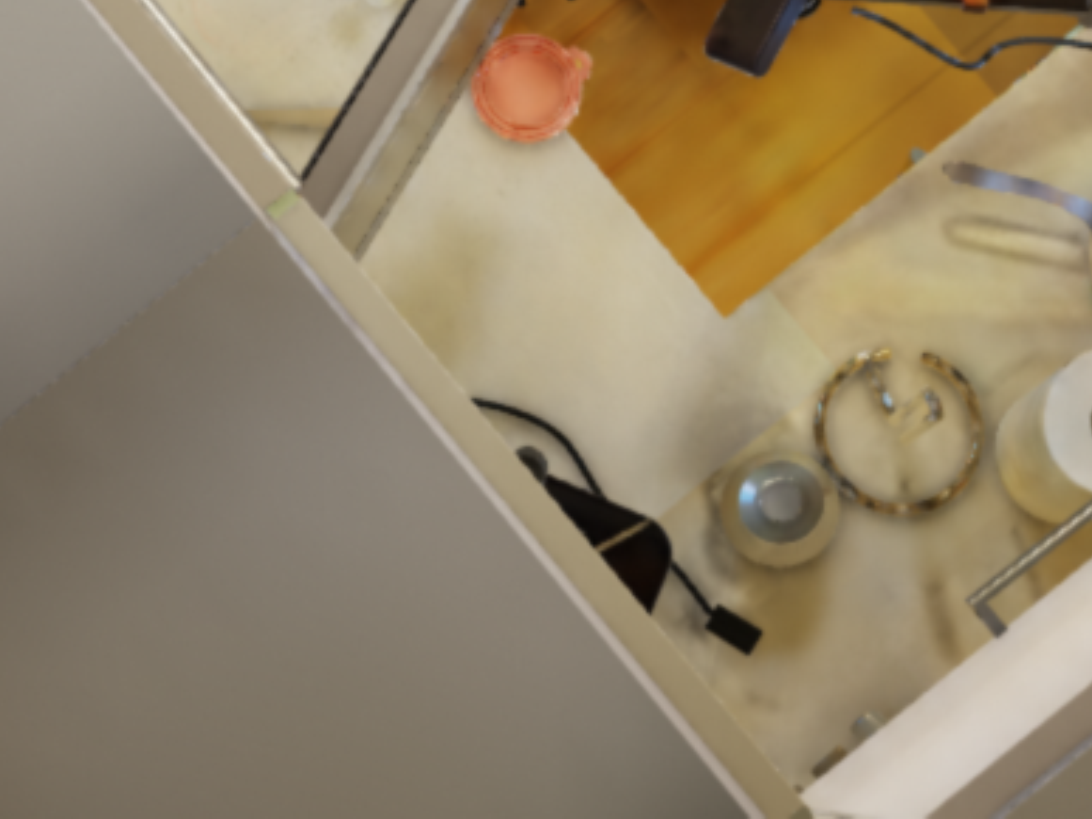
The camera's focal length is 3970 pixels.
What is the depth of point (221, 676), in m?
1.931
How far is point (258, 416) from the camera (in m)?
1.947
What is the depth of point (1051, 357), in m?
3.294
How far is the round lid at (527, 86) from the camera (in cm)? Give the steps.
Real size ~ 9.2 cm
Opposite edges: (509, 138), (545, 37)
Size in the image = sqrt((545 - 509)**2 + (138 - 37)**2) = 107 px
Distance from the camera = focal length * real size / size in the image = 3970 * 9.2 / 107 = 341.3 cm
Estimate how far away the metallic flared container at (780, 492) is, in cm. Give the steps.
Real size ~ 9.7 cm
Opposite edges: (778, 449), (778, 567)
Size in the image = 567 - 449 = 118 px
Distance from the camera = focal length * real size / size in the image = 3970 * 9.7 / 118 = 326.3 cm
